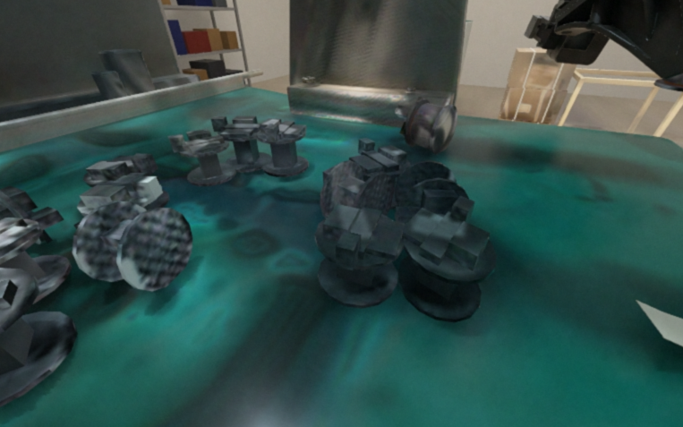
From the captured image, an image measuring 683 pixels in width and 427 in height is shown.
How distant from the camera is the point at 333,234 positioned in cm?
8.8

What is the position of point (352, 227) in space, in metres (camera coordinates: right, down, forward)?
(0.004, 0.005, 0.090)

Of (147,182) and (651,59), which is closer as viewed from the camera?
(147,182)

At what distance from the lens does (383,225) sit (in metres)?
0.093

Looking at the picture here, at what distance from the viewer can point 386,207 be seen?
0.125 meters

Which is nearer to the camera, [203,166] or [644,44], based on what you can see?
[203,166]

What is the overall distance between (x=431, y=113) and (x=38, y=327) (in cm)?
21.0

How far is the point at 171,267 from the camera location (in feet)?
0.336

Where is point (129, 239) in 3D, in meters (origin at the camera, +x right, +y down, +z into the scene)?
(-0.064, 0.008, 0.085)

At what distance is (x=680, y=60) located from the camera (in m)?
0.162

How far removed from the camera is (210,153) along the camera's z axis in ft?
0.500

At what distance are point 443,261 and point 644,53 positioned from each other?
232 mm

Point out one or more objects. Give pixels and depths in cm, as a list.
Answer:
- metallic spool [422, 128]: 18.8 cm

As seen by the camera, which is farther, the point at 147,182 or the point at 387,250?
the point at 147,182

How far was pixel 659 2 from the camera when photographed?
6.94 inches

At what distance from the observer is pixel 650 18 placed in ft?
0.584

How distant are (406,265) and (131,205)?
10.5 centimetres
